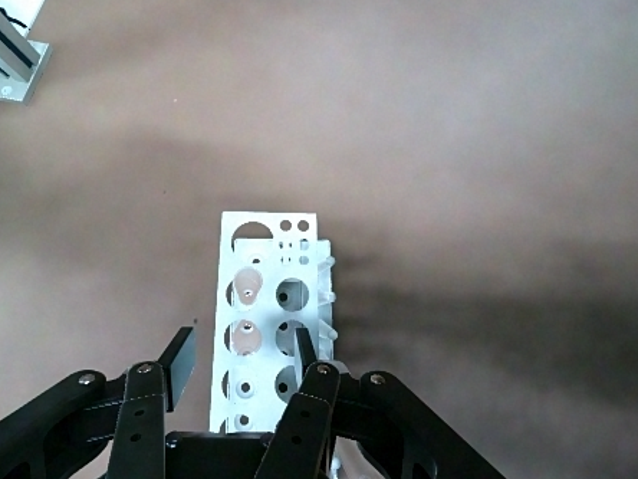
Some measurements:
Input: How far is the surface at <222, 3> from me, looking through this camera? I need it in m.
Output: I'd say 0.355 m.
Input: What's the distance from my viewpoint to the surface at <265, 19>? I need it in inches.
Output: About 14.2 in.
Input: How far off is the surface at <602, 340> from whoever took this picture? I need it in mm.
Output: The surface at <602, 340> sits about 350 mm away.
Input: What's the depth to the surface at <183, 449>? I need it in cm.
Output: Close to 7.0 cm.
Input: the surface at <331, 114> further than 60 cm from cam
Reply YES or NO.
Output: NO
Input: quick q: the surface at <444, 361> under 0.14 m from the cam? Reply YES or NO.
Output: NO
